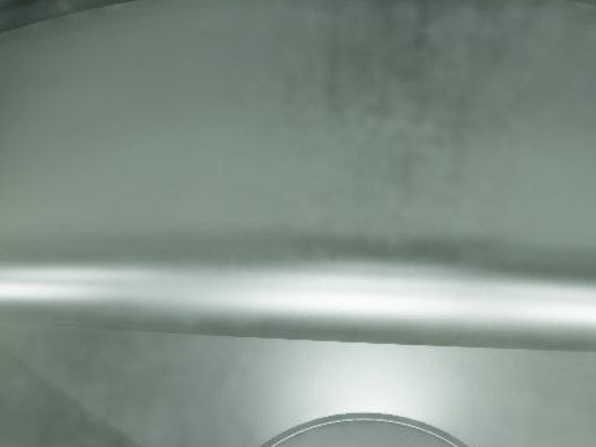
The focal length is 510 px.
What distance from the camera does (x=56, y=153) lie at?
0.20 meters

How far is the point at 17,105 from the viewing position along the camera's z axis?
0.18 m

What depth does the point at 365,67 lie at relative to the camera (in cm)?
15.7

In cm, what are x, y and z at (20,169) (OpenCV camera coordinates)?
(-12.5, -2.9, 20.7)

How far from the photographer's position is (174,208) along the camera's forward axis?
0.21 metres

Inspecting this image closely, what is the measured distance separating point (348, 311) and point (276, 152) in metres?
0.07

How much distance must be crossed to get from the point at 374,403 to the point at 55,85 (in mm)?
174

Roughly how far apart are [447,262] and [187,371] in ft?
0.38

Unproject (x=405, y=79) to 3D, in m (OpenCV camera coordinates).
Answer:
(0.033, -0.047, 0.157)

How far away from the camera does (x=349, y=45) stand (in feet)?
0.50

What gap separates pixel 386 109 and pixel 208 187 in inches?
3.01

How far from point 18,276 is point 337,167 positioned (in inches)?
6.92

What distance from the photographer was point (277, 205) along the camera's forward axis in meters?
0.20

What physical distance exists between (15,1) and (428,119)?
0.493ft

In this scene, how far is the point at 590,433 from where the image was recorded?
0.521 ft

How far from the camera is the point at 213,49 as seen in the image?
16.1cm

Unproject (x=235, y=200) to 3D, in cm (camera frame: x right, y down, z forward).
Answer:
(-2.5, -0.9, 20.3)

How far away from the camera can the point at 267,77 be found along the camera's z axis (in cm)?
16.6
